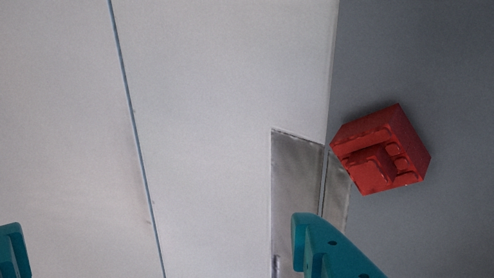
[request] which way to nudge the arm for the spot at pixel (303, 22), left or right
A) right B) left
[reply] A) right
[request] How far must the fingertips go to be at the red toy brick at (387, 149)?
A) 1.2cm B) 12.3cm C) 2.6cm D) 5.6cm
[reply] B) 12.3cm
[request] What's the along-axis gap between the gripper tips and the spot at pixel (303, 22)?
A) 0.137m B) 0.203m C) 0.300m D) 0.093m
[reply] A) 0.137m
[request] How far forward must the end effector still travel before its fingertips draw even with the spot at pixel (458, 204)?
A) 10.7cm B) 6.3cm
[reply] A) 10.7cm
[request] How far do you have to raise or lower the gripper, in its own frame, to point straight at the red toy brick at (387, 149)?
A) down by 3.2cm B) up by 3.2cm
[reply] A) down by 3.2cm
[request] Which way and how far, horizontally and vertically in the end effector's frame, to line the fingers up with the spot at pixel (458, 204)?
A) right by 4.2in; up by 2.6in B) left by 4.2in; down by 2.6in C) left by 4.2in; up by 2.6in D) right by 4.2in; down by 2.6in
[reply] D) right by 4.2in; down by 2.6in
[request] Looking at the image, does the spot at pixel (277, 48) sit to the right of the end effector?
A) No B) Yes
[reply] B) Yes
